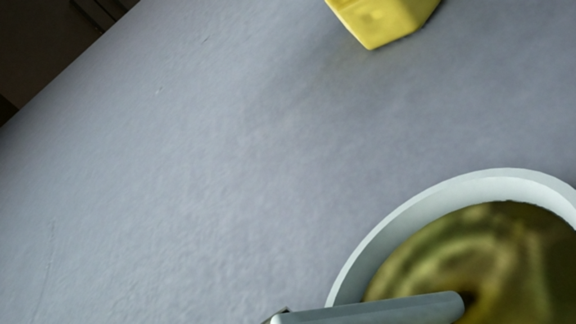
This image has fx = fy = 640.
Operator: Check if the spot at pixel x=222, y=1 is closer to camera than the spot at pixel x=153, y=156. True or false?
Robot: false
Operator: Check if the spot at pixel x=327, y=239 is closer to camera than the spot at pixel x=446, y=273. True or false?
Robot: false
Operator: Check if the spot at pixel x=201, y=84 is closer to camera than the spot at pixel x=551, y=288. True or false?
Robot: false
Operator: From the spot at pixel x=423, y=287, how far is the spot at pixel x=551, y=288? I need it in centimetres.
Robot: about 2.0 centimeters
